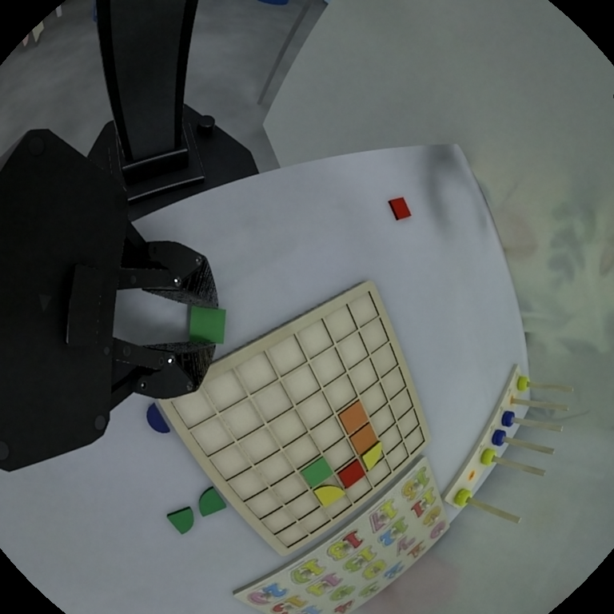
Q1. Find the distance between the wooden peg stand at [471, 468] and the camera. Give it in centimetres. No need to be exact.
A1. 33

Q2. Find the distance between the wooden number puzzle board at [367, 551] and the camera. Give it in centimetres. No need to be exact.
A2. 23

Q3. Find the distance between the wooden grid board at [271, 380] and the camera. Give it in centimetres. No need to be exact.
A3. 22

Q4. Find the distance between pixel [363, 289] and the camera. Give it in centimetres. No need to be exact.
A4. 26

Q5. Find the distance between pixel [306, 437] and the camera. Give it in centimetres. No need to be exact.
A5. 23

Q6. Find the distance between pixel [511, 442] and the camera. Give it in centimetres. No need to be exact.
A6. 33

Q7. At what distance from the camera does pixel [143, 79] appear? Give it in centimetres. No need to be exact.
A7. 27

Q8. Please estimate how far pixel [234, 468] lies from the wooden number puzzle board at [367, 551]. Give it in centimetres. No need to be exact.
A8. 22

